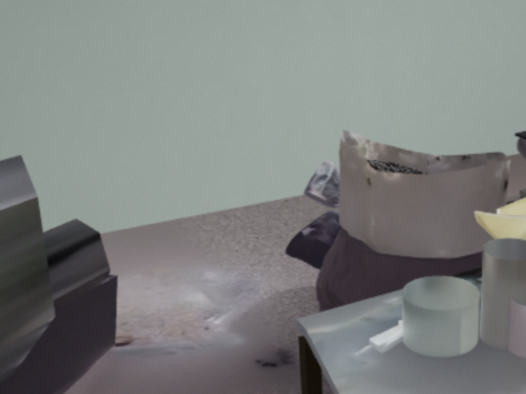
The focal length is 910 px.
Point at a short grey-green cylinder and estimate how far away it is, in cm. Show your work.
Position in the image: (441, 334)
Opposite edges: (402, 317), (478, 317)
Apparent size = 478 − 402 = 76 px
Physical size ≈ 21.6 cm
Distance from the camera = focal length × physical size ÷ apparent size = 910 × 21.6 ÷ 76 = 258.6 cm
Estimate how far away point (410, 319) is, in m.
2.563
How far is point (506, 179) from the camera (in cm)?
319.8
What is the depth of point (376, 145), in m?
3.362
